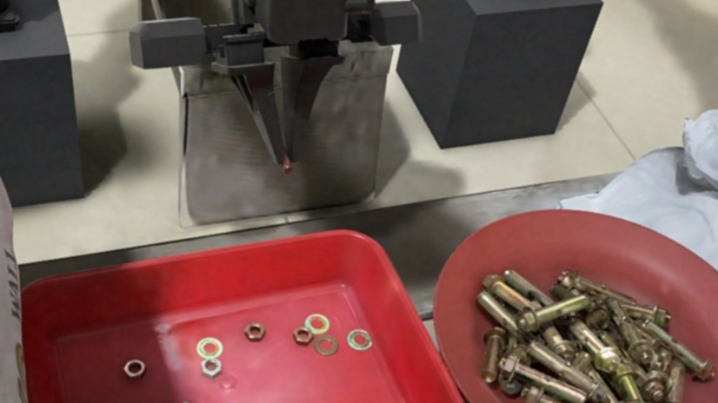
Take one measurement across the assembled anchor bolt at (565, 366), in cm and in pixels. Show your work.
Actual size ≈ 5.5 cm
Endpoints: (533, 341), (606, 399)
Size in pixels = √((606 − 533)² + (399 − 341)²) = 93 px
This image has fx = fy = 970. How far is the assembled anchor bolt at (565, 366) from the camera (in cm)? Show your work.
Depth = focal length × actual size ÷ size in pixels = 970 × 5.5 ÷ 93 = 57.4 cm
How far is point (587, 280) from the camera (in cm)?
67.3
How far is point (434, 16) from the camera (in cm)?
101.6
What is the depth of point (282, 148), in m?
0.65
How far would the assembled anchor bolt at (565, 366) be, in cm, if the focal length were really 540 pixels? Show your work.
Depth = focal length × actual size ÷ size in pixels = 540 × 5.5 ÷ 93 = 31.9 cm
